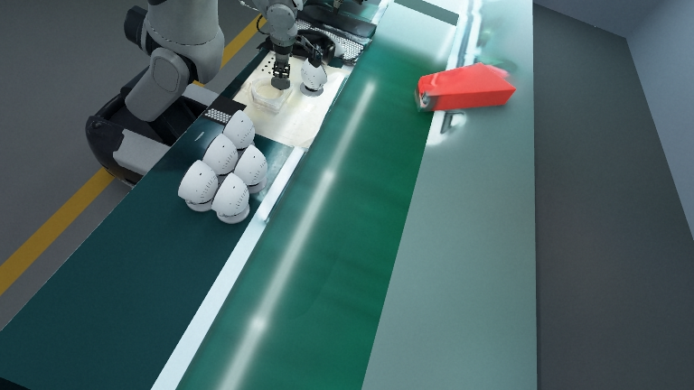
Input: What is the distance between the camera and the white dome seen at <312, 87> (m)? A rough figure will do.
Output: 1.30 metres
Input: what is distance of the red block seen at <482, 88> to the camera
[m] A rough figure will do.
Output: 1.46 metres
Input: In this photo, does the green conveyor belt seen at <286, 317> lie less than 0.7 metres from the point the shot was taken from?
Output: no
